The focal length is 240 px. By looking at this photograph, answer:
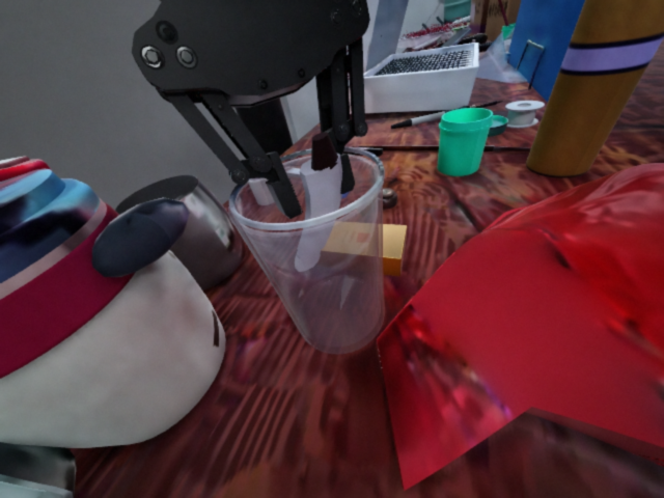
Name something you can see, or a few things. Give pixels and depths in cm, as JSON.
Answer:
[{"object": "white rectangular container", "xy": [443, 82], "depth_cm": 50.3}, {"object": "clear plastic bag", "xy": [489, 70], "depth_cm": 68.7}, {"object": "yellow spray can", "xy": [586, 109], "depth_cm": 25.1}, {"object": "small white tube", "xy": [317, 188], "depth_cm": 11.3}, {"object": "green cup", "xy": [459, 131], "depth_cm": 30.5}]

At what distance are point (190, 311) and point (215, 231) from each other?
109 mm

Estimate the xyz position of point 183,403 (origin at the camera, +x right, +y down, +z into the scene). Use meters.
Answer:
(-0.103, 0.106, 0.167)

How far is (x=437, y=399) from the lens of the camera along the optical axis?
0.467ft

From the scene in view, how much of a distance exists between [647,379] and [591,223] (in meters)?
0.10

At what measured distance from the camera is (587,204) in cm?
18.8

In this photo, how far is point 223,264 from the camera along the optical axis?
264 millimetres

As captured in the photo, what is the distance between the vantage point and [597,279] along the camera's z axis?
0.473 ft

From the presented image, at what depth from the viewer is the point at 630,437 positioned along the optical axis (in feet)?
0.34

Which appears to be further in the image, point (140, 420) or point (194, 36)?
point (140, 420)

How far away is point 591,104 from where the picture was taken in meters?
0.25

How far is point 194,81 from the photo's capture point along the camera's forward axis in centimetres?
8.5

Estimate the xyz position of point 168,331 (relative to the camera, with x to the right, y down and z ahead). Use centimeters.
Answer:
(-9.7, 4.9, 14.4)

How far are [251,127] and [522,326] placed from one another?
735mm

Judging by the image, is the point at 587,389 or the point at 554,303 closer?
the point at 587,389

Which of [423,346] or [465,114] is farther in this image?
[465,114]

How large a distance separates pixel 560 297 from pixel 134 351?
0.25 metres

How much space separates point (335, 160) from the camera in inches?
4.29
